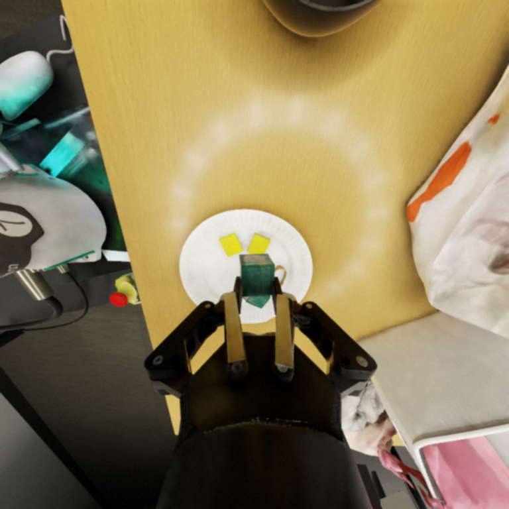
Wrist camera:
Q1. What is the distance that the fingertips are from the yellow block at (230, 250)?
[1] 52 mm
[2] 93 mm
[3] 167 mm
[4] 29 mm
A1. [2]

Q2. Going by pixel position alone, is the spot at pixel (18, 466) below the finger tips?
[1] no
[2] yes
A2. [2]

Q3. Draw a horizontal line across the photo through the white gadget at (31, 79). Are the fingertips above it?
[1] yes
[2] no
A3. [2]

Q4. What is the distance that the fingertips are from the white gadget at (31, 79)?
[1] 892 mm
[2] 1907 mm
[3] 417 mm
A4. [3]

